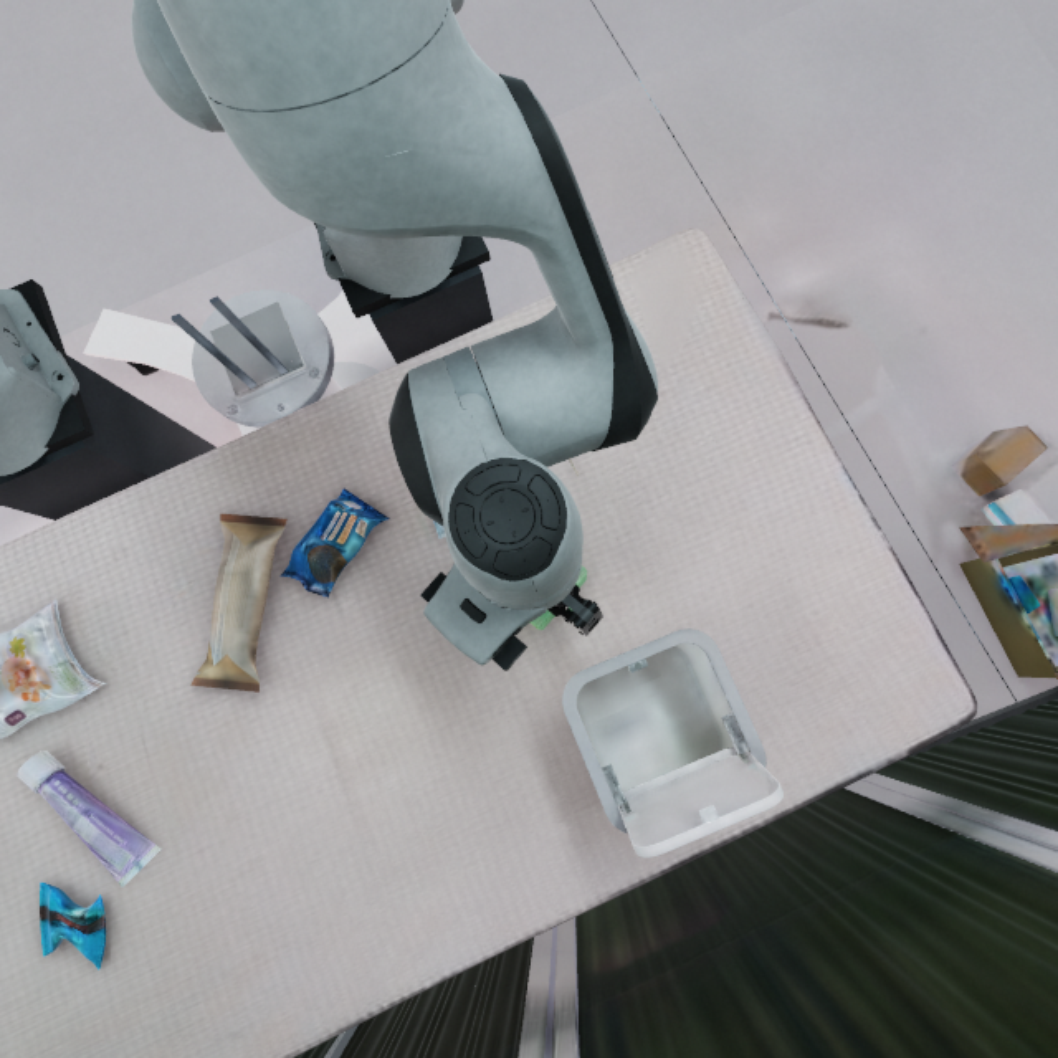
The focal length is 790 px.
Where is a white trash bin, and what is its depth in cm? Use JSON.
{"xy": [640, 739], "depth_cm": 81.4}
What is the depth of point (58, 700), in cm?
83.7
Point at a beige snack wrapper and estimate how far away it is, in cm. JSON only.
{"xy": [233, 645], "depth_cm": 82.4}
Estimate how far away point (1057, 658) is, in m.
1.446
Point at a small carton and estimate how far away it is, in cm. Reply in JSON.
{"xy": [1005, 450], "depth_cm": 146.9}
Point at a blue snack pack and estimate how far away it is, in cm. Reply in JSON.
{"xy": [336, 541], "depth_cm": 84.2}
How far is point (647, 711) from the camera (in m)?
0.819
